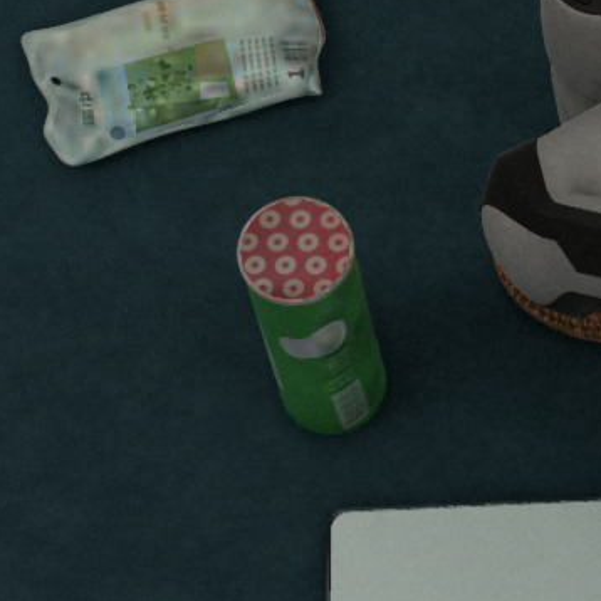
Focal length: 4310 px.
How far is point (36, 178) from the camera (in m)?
2.828
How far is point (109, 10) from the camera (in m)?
2.846
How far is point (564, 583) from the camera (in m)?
2.639
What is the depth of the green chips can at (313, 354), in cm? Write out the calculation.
Physical span ≈ 6.6 cm
Opposite edges: (272, 366), (375, 336)
Span in the image = sqrt((375 - 272)^2 + (366 - 336)^2) = 107 px
Depth = focal length * physical span / span in the image = 4310 * 6.6 / 107 = 265.9 cm
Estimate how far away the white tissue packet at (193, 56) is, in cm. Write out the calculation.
Physical span ≈ 18.5 cm
Opposite edges: (47, 100), (320, 19)
Span in the image = sqrt((320 - 47)^2 + (100 - 19)^2) = 285 px
Depth = focal length * physical span / span in the image = 4310 * 18.5 / 285 = 279.8 cm
